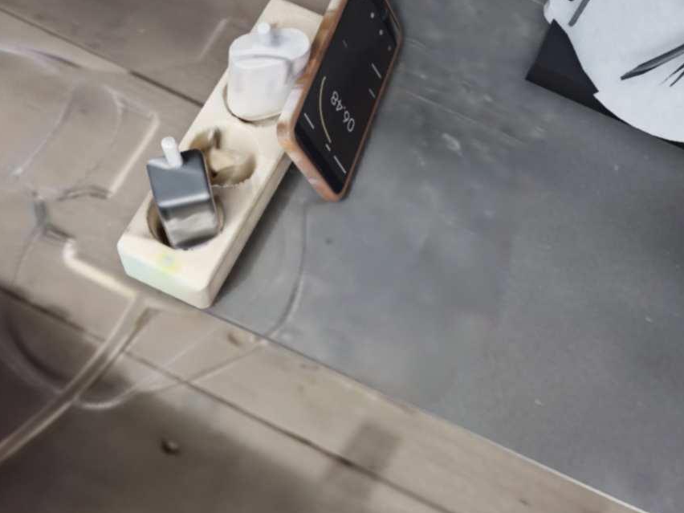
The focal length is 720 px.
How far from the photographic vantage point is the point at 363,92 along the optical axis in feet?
1.516

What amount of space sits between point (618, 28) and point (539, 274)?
0.169m

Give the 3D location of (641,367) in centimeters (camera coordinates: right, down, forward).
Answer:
(17.9, 6.6, 43.8)

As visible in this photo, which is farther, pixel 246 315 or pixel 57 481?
pixel 246 315

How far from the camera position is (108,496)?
1.218 ft

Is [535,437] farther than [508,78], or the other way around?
[508,78]

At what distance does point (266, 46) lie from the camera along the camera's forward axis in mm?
393

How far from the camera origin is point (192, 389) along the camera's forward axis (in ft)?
1.313

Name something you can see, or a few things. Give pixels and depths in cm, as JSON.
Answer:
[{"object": "dark grey charger", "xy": [186, 204], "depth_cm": 35.7}, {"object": "white charger", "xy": [254, 61], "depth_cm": 38.9}, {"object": "brown cased phone", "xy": [327, 94], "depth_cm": 42.8}]

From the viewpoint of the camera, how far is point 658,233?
480mm

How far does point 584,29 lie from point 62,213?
1.194ft

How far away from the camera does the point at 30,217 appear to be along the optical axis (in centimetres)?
42.9

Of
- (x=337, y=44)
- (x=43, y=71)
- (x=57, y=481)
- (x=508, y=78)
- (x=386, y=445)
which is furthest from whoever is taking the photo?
(x=508, y=78)

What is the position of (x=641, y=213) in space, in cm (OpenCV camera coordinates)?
(19.7, -2.8, 48.4)

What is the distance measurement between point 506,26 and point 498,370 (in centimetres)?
26.2

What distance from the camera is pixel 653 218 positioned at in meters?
0.484

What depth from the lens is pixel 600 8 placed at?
0.484 meters

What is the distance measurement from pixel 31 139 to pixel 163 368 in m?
0.173
